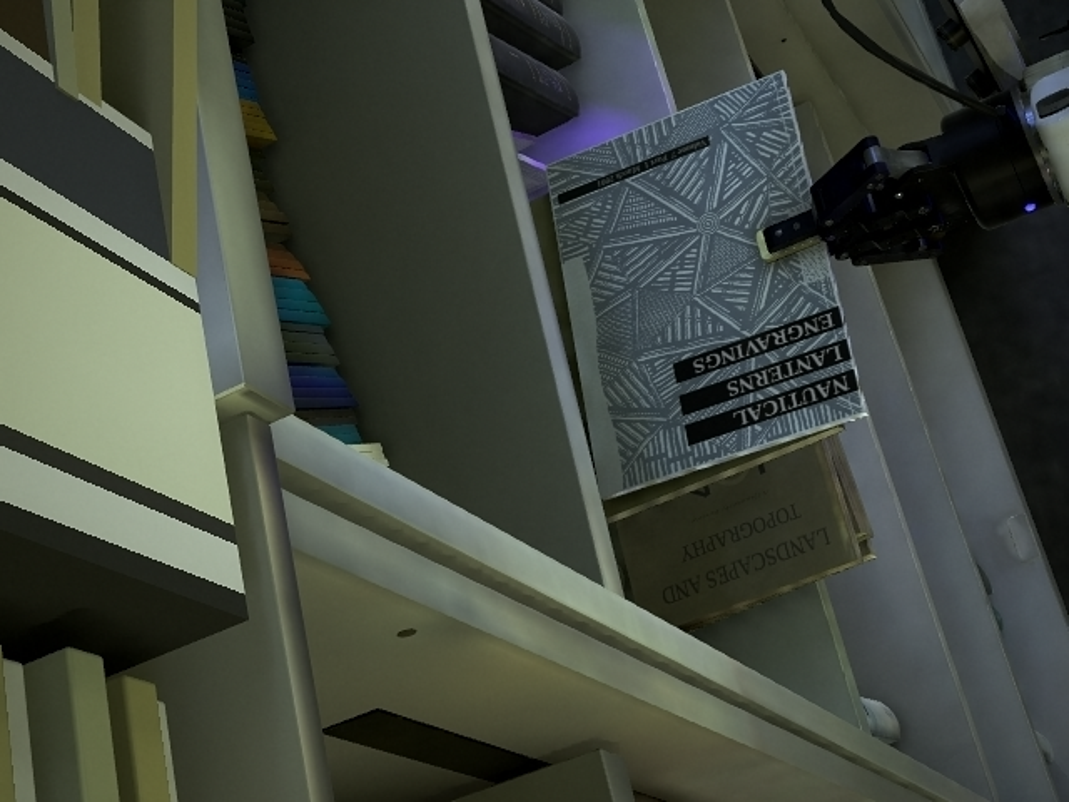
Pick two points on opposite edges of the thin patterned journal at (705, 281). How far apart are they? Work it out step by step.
Real span ≈ 17.4 cm
Edge pixels: (569, 315), (828, 252)
Span in pixels = √((828 − 569)² + (315 − 252)²) = 267 px
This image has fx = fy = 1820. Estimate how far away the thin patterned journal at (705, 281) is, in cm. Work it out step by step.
Distance from the camera = focal length × real span / span in pixels = 1820 × 17.4 / 267 = 118.6 cm
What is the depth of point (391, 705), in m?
0.666
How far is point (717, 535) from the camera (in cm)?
122.8
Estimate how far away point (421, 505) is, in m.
0.603
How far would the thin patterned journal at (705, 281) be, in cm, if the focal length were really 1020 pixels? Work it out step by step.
Distance from the camera = focal length × real span / span in pixels = 1020 × 17.4 / 267 = 66.5 cm
